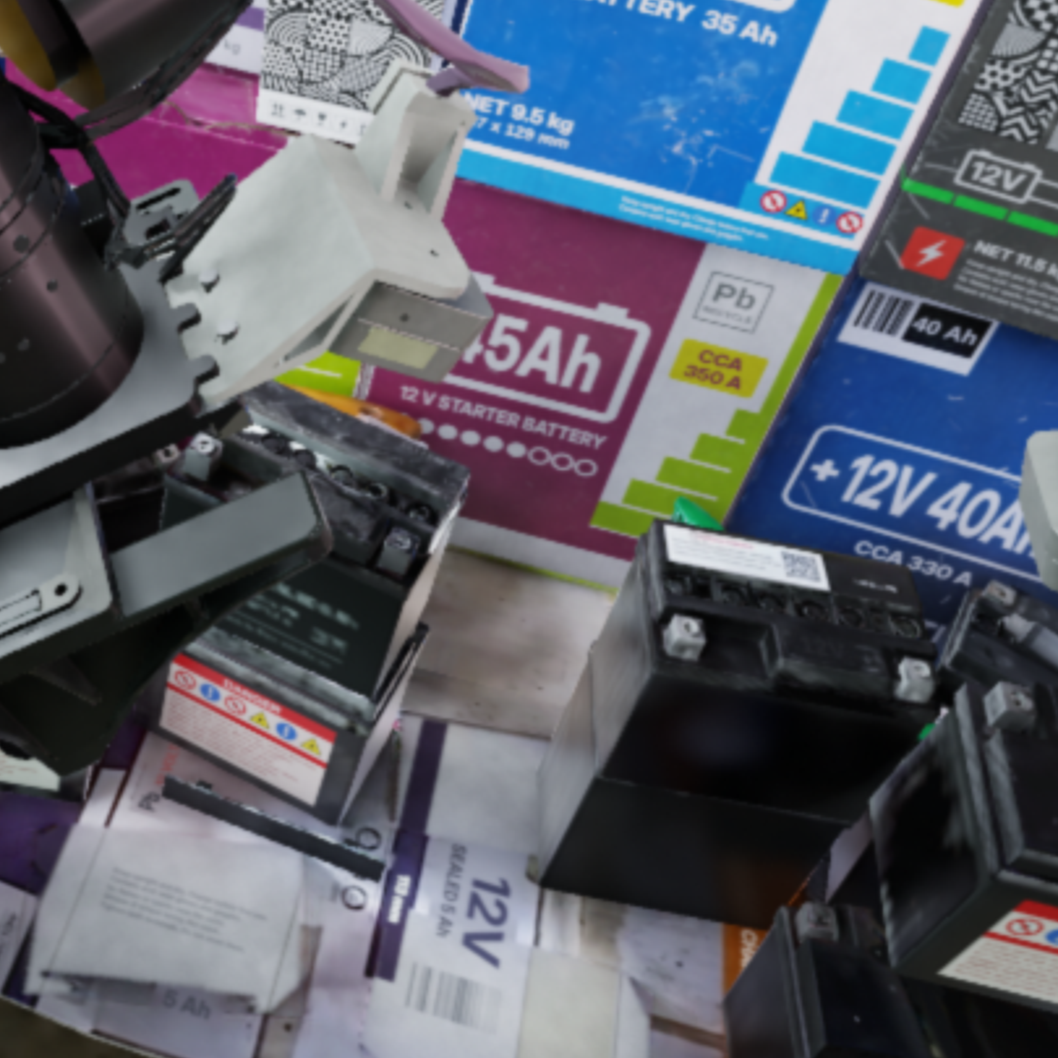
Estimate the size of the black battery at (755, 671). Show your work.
Real size ~ 13.8 cm
Edges: (595, 640), (940, 707)
Size in pixels = sqrt((940 - 595)**2 + (707 - 640)**2) = 351 px
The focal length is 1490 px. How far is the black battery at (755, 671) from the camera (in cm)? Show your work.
Distance = focal length * real size / size in pixels = 1490 * 13.8 / 351 = 58.6 cm
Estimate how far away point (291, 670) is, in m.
0.652
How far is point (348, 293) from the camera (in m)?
0.339
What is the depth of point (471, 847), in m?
0.700
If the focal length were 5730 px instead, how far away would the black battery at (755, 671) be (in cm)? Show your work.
Distance = focal length * real size / size in pixels = 5730 * 13.8 / 351 = 225.3 cm
